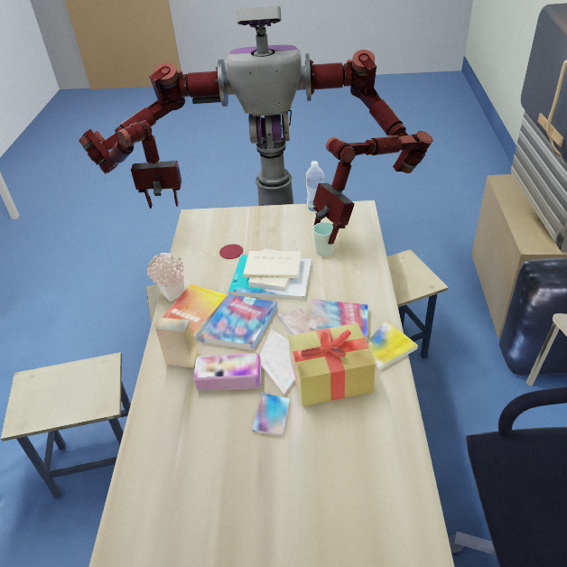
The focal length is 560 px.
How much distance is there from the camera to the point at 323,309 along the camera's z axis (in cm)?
177.3

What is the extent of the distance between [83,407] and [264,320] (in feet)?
2.350

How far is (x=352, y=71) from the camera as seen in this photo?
83.22 inches

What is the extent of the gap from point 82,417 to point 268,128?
4.218ft

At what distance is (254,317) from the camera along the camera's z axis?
5.791 ft

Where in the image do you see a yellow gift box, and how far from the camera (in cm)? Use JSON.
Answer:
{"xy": [343, 366], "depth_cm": 147.2}

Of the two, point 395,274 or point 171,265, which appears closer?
point 171,265

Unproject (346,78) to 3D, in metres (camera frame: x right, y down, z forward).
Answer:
(0.239, -0.781, 2.118)

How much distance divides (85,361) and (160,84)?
1.083 meters

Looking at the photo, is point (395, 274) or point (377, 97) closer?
point (377, 97)

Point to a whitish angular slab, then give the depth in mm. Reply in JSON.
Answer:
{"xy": [271, 364], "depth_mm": 1632}

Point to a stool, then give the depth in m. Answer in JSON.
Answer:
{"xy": [39, 395], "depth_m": 1.965}

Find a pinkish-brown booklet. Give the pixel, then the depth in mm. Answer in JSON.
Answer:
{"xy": [296, 323], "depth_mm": 1739}

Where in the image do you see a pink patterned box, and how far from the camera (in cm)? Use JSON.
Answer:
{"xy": [215, 374], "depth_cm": 155.9}

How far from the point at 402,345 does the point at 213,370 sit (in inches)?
21.92

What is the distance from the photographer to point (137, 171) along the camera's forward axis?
6.428 feet

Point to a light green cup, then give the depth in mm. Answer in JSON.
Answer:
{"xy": [322, 249], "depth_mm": 1985}

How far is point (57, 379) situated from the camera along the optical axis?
2017 mm

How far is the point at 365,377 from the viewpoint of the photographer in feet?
4.913

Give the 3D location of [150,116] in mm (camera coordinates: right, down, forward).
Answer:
(-520, -650, 2174)

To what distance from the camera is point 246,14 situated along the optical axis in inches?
76.61

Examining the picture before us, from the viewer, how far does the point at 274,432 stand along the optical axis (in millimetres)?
1457

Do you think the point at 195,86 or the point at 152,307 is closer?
the point at 195,86
